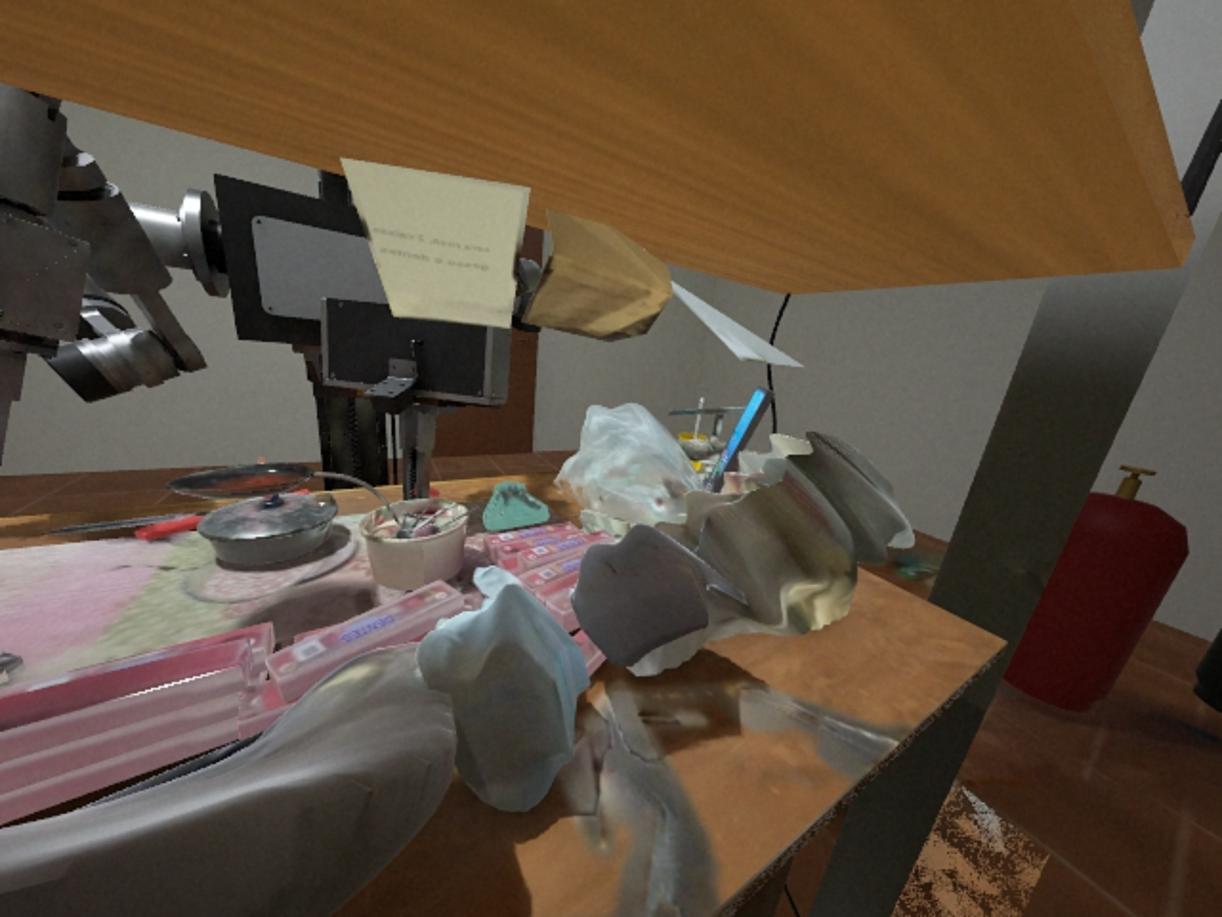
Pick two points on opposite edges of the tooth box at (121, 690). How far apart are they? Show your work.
Actual size ≈ 2.4 cm
Opposite edges: (115, 670), (131, 723)
Size in pixels = √((131 - 115)² + (723 - 670)²) = 55 px
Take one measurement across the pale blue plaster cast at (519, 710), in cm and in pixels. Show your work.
Actual size ≈ 8.7 cm
Opposite edges: (460, 613), (557, 773)
Size in pixels = √((557 - 460)² + (773 - 613)²) = 187 px
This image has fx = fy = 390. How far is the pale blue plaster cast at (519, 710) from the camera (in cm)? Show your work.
Depth = focal length · actual size / size in pixels = 390 · 8.7 / 187 = 18.1 cm
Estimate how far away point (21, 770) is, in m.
0.14
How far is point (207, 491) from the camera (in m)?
0.23
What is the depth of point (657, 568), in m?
0.21
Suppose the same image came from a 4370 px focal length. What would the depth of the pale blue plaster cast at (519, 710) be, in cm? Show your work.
Depth = focal length · actual size / size in pixels = 4370 · 8.7 / 187 = 203.3 cm
